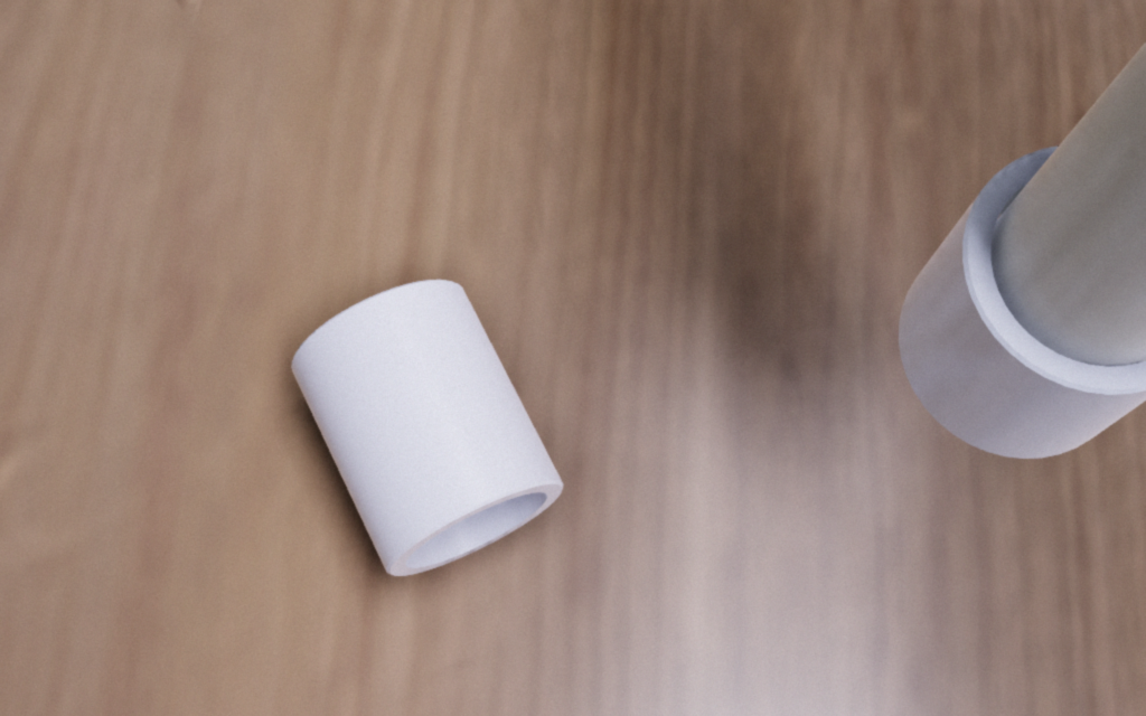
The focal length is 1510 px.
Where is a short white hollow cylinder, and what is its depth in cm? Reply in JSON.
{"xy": [420, 356], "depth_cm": 25.1}
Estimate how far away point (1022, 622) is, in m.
0.278
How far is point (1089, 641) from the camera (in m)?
0.278
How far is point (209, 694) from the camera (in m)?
0.264
